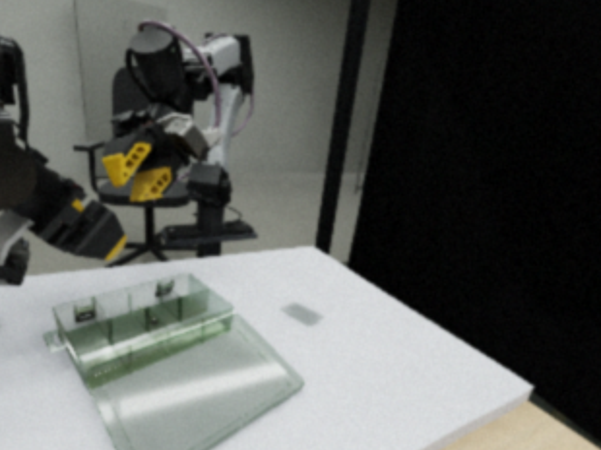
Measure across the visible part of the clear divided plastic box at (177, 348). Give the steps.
Physical span ≈ 18.8 cm
Endpoints: (95, 403), (234, 311)
Apparent span = √((234 - 95)² + (403 - 311)²) = 167 px
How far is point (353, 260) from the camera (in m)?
1.928
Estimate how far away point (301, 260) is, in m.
0.744
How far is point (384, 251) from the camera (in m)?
1.767
